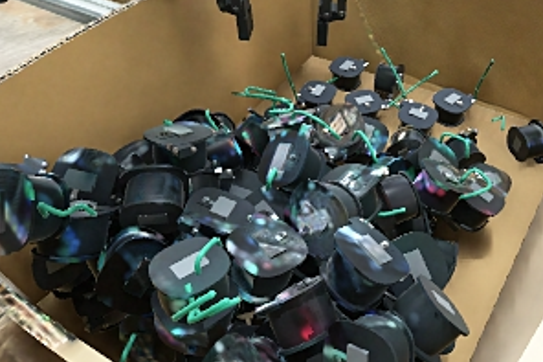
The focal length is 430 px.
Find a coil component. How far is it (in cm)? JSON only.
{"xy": [11, 204], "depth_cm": 17.2}
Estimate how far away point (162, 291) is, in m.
0.170
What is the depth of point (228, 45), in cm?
37.7
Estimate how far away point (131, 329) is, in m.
0.243
